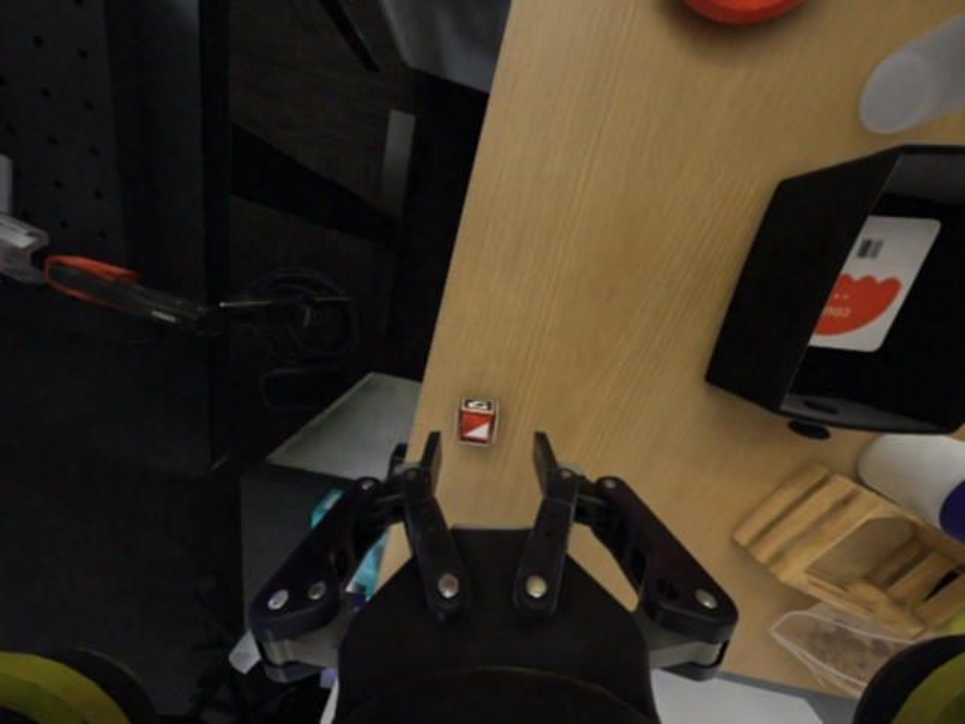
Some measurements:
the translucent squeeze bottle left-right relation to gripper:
right
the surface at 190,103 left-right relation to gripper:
left
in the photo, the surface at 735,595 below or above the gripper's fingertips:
below
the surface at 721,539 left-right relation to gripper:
right
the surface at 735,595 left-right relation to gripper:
right
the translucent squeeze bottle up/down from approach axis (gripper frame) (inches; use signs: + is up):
8.2
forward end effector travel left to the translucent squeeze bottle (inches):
1.8
